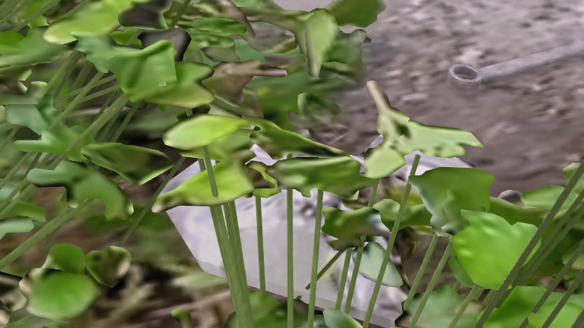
Compare the silver combination wrench @ (534, 59) with the point at (277, 153): which one is closer to the camera? Answer in a sentence. Answer: The point at (277, 153) is nearer.
Compare the point at (332, 292) with the green leafy weed @ (159, 55): which one is closer to the camera? Answer in a sentence. Answer: The green leafy weed @ (159, 55) is nearer.
From this vantage point, how far off is the point at (5, 212)? Tell me briefly. Answer: Roughly 43.6 cm.
